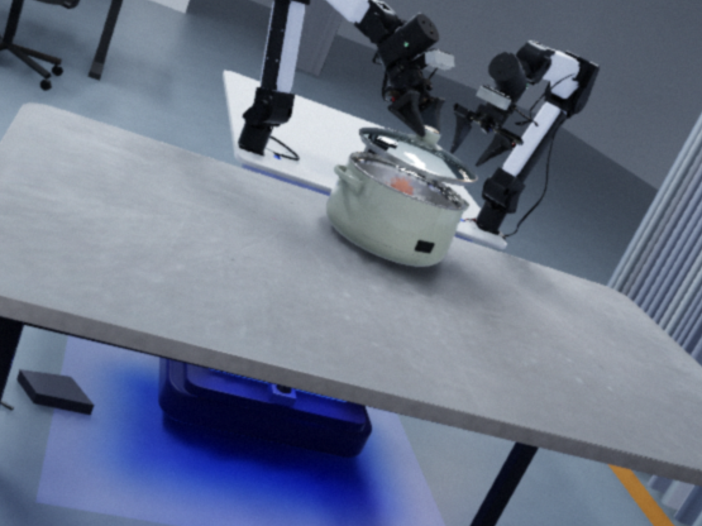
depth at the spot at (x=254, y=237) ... 1.38 m.
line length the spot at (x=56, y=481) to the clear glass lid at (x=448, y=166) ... 1.07 m.
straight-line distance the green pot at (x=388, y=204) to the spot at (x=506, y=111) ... 0.40 m.
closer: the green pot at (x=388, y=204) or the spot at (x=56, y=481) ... The green pot at (x=388, y=204).
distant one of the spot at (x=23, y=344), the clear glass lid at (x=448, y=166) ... The spot at (x=23, y=344).
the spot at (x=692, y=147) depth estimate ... 3.06 m.
